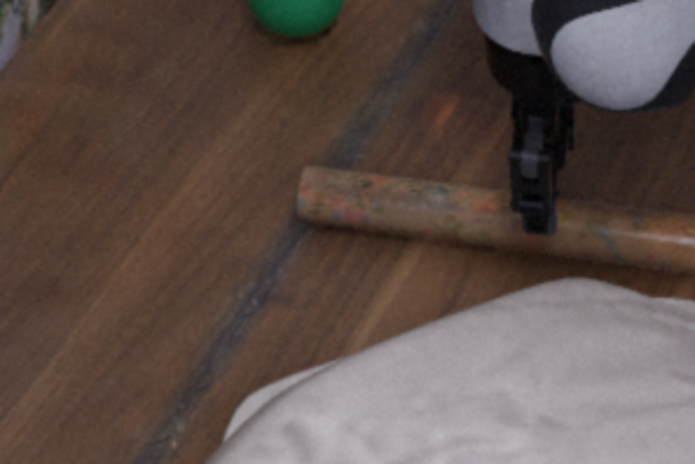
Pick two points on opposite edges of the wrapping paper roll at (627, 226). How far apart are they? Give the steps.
Actual size ≈ 3.8 cm
Edge pixels: (622, 264), (630, 206)
Size in the image = √((630 - 622)² + (264 - 206)²) = 59 px
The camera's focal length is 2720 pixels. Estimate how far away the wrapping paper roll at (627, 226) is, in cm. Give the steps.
Distance = focal length × actual size / size in the image = 2720 × 3.8 / 59 = 175.2 cm
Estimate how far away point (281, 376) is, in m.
1.765
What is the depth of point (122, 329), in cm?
179.4
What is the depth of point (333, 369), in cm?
164.1
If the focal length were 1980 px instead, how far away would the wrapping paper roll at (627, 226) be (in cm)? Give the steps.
Distance = focal length × actual size / size in the image = 1980 × 3.8 / 59 = 127.5 cm
